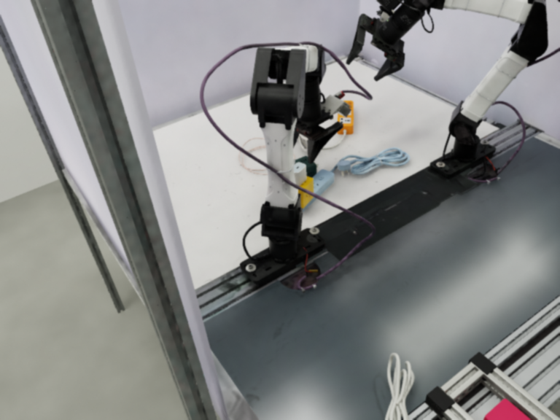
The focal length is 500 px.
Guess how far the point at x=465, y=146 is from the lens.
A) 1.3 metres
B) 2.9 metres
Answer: A
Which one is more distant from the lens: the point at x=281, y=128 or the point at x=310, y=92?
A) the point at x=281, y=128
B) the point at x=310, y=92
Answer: B
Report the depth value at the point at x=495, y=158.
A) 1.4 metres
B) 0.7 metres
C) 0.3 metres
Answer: A
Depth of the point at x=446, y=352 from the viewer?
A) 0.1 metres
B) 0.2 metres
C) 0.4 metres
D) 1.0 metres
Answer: D
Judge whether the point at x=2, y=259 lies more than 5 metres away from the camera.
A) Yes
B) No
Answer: B
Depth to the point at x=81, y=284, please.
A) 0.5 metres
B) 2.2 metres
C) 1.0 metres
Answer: B
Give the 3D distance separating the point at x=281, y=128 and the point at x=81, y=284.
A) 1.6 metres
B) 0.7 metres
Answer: A
